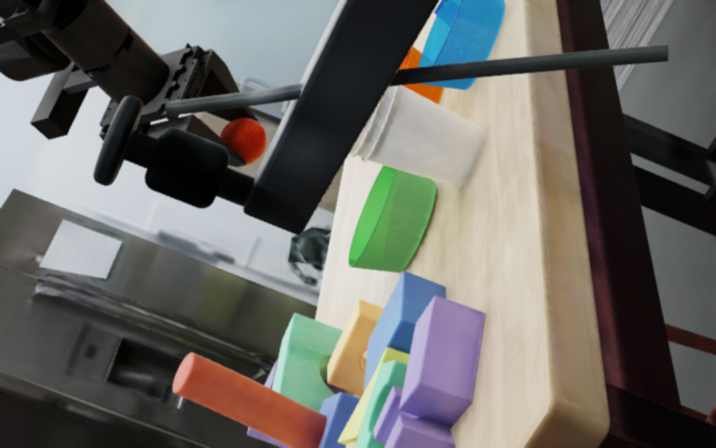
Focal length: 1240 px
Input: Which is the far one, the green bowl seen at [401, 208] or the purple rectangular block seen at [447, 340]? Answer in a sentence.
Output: Between the green bowl seen at [401, 208] and the purple rectangular block seen at [447, 340], the greater distance from the camera belongs to the green bowl.
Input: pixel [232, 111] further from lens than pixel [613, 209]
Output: yes
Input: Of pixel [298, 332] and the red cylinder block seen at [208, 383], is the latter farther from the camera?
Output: no
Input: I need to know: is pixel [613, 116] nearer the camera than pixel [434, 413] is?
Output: no
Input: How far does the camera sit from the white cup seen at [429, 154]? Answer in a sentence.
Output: The white cup seen at [429, 154] has a depth from the camera of 1069 mm.
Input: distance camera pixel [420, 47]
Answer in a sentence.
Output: Pixel [420, 47] lies at roughly 1669 mm from the camera.
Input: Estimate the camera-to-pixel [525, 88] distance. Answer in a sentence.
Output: The z-distance from the camera to pixel [525, 88] is 1011 mm.
